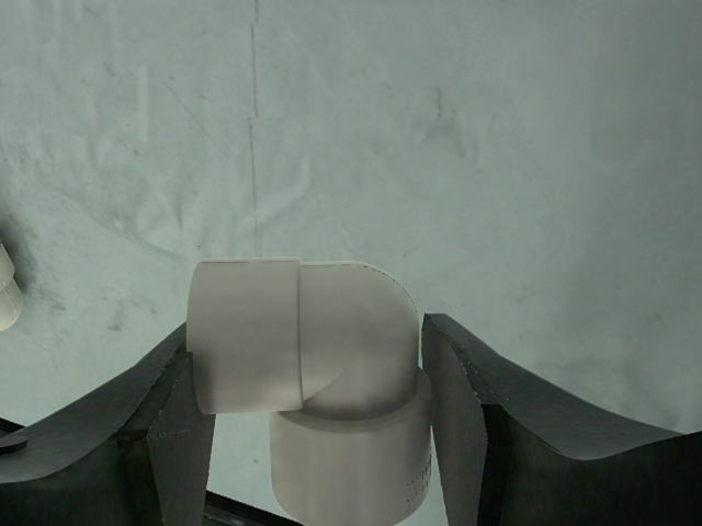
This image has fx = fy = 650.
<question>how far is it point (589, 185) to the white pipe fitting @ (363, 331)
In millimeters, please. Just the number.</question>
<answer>123</answer>
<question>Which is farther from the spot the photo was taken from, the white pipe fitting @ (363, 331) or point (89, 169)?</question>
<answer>point (89, 169)</answer>
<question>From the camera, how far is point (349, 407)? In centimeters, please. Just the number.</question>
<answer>12.6</answer>
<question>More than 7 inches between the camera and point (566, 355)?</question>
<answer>yes</answer>
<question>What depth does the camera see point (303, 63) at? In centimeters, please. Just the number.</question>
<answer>22.4</answer>
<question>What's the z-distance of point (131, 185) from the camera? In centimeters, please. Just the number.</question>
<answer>27.4</answer>
